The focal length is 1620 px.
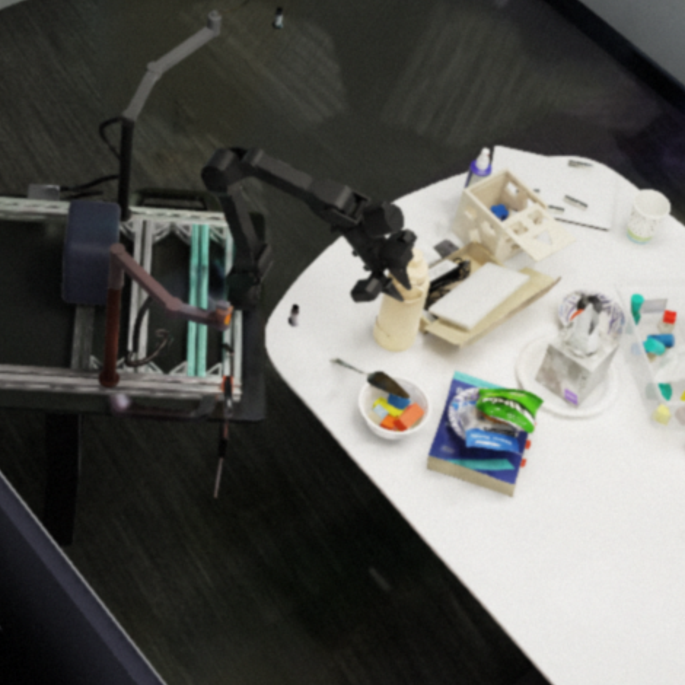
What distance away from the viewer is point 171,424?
4.27 metres

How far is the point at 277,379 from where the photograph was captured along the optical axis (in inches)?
173.71

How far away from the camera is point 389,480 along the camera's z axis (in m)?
3.31

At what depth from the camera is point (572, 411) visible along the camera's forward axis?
3.46 meters

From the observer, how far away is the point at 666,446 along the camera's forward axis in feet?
11.37

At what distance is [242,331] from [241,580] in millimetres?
799

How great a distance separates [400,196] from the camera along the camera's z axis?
16.119 feet

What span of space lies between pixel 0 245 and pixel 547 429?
125.7cm

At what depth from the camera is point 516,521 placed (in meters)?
3.29

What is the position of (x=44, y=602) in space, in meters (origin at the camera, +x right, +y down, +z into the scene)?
(-0.300, 0.262, 1.625)

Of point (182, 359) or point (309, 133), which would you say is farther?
point (309, 133)

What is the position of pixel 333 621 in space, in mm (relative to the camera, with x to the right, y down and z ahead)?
(-23, 685, 3971)

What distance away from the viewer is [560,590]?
320.4cm

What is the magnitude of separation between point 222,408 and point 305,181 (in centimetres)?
52.6

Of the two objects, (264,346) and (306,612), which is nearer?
(264,346)

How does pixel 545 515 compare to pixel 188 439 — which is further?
pixel 188 439

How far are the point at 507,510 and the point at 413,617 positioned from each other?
79.7 centimetres
